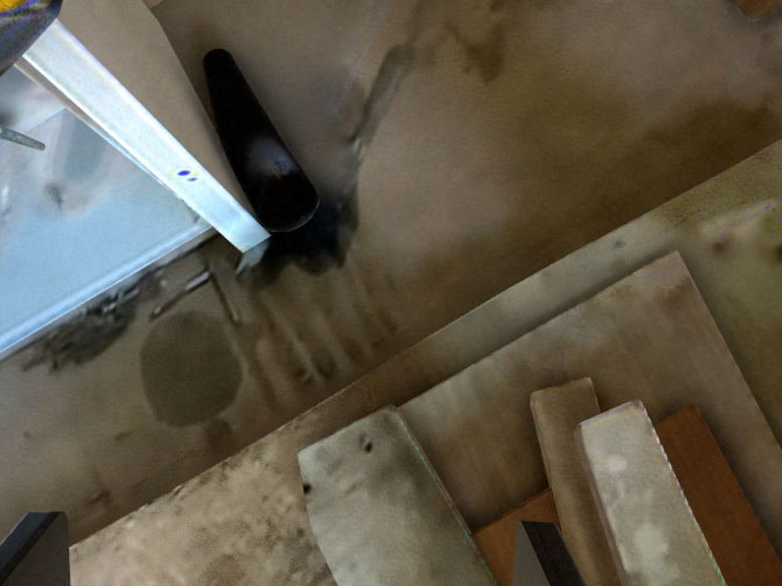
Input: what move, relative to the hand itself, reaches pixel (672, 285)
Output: 13.8 centimetres right, 2.5 centimetres up and 15.6 centimetres forward to reach pixel (672, 285).
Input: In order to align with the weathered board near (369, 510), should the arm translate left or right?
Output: Hmm, right.
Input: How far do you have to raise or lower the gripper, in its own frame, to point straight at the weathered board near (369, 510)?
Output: The gripper's vertical error to the weathered board near (369, 510), expressed in its own frame, is 5.4 centimetres down.
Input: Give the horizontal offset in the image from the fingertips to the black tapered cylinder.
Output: Estimate: 4.8 centimetres left.
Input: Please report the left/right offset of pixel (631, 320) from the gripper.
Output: Best guess: 12.2 centimetres right.
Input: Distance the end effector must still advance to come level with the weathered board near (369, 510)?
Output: Roughly 12.2 centimetres.
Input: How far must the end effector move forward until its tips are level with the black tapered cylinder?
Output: 25.2 centimetres ahead.
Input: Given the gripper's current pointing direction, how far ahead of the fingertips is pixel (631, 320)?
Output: 15.3 centimetres along the approach axis.
